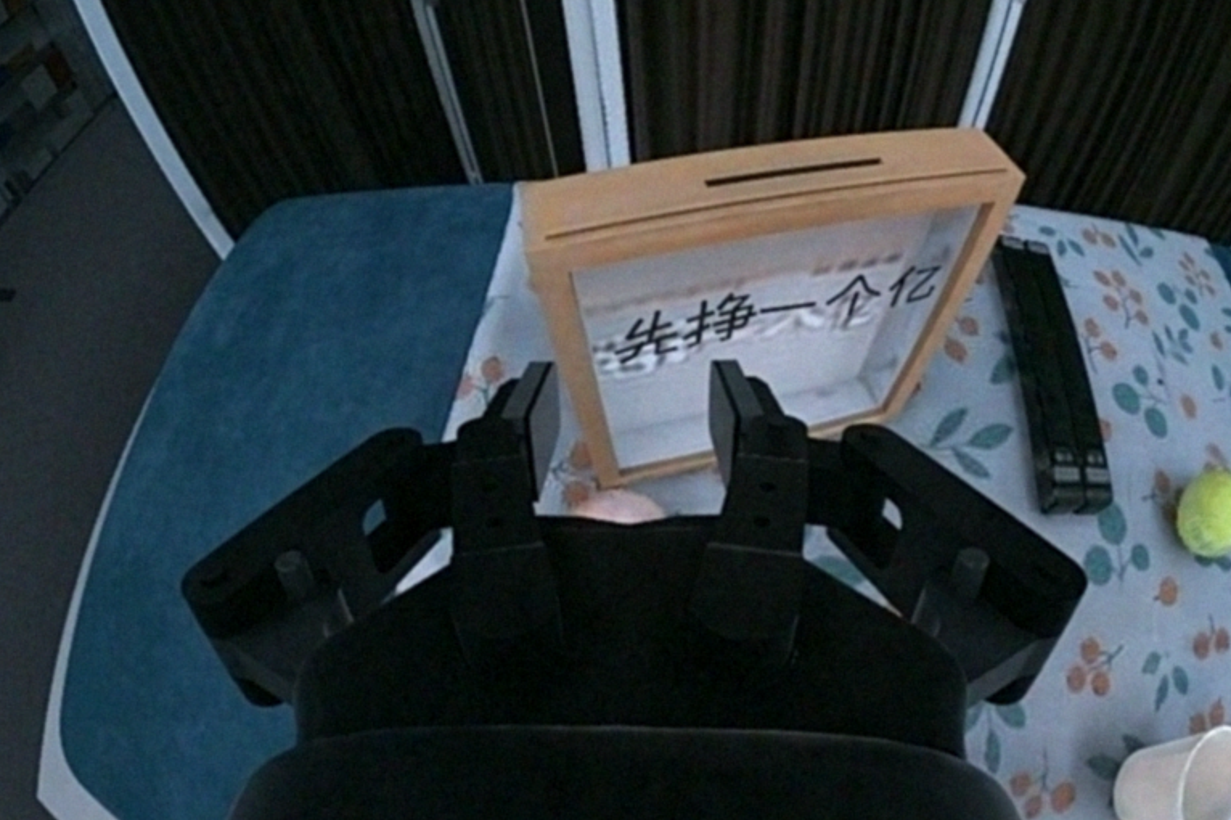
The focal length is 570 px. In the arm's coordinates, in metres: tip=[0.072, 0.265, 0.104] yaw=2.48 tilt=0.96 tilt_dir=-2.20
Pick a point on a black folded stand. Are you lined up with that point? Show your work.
Black folded stand: at (1069, 396)
Going straight down, the gripper lands at: (659, 564)
Offset right in the picture ≈ 0.323 m
Offset up in the picture ≈ 0.092 m
Picture right, in the arm's axes = (cos(yaw), sin(yaw)) = (cos(2.48), sin(2.48)) = (-0.789, 0.614)
Picture up, in the arm's axes = (-sin(yaw), cos(yaw)) = (-0.614, -0.789)
Move = offset right × picture right + offset up × picture up = 0.323 × (-0.789, 0.614) + 0.092 × (-0.614, -0.789) = (-0.311, 0.126) m
Goal = tip + move = (0.072, 0.265) + (-0.311, 0.126) = (-0.239, 0.391) m
Distance to move = √((-0.311)² + 0.126²) = 0.336 m
Lined up (within 0.02 m)? 0.336 ≥ 0.02, so no
